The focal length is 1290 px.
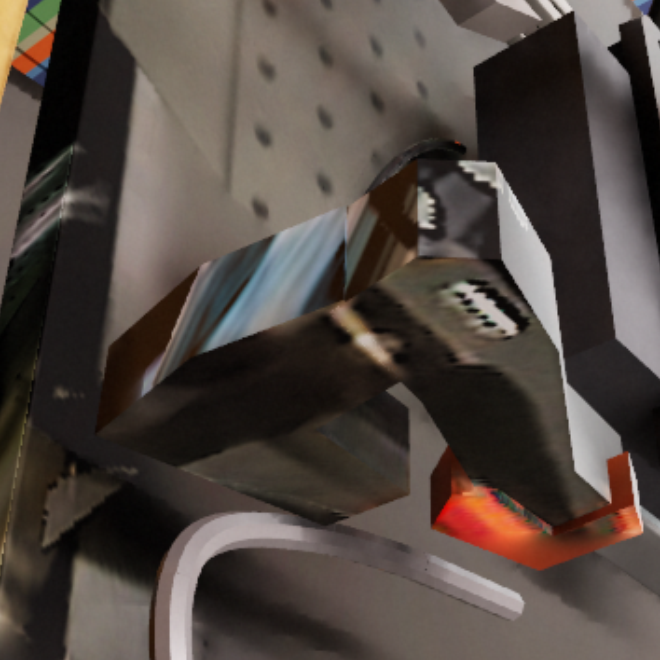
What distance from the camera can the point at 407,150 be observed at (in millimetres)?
449

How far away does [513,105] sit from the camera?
43.9 centimetres

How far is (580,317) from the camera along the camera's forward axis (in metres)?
0.37

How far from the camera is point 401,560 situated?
278mm

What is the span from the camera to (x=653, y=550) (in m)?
0.45

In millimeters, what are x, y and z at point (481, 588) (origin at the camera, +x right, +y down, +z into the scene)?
(35, 60, 298)

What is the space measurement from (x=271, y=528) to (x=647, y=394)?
0.561 ft

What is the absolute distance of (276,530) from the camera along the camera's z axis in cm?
25.0

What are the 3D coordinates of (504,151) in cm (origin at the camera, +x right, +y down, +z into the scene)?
(5.8, -6.0, 43.0)

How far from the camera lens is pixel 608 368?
0.37 m

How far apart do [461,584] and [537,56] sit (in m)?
0.22

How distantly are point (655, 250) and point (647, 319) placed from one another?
1.51 inches

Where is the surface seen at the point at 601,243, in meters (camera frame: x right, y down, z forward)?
(0.080, -0.026, 0.381)

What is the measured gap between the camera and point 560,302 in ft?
1.25

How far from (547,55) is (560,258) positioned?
0.09 m

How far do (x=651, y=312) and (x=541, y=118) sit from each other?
0.08 meters

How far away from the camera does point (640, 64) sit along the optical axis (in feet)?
1.51
